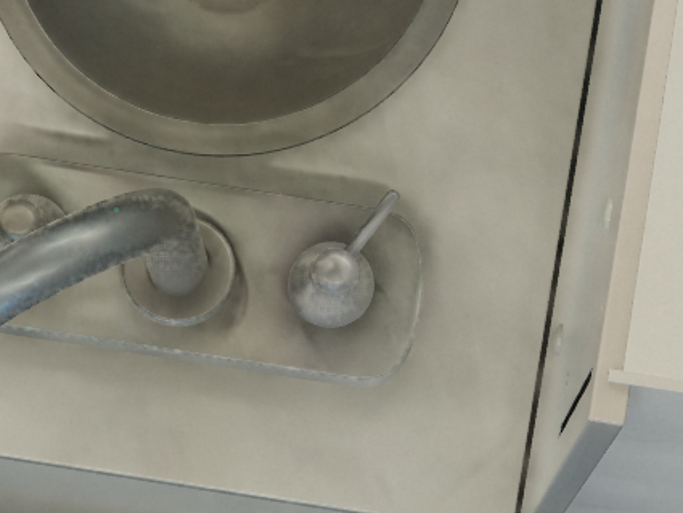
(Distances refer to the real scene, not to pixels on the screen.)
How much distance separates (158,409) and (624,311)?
403 millimetres

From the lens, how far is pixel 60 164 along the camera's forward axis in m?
1.41

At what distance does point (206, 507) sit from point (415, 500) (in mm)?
153

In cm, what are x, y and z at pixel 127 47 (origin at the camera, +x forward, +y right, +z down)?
(147.2, -7.3, -7.1)

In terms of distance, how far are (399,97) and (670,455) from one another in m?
0.30

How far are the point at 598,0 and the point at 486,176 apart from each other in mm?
73

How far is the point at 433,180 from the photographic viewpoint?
1.42 meters

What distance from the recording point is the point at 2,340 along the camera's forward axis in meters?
1.42

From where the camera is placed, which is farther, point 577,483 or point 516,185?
point 516,185

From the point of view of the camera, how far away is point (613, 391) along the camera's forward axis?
1.03m

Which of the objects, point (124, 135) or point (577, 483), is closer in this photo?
point (577, 483)

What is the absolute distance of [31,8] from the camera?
1.43m

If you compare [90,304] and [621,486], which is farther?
[90,304]

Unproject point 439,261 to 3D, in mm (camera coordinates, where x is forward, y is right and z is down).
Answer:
(1421, 32, 2)

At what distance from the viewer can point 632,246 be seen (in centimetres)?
103.6

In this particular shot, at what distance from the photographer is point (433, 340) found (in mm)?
1417

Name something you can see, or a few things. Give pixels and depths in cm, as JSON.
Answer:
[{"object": "tap knob", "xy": [322, 277], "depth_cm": 135.3}, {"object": "tap spout", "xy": [40, 270], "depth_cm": 125.4}]

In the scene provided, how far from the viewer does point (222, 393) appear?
1.41 m
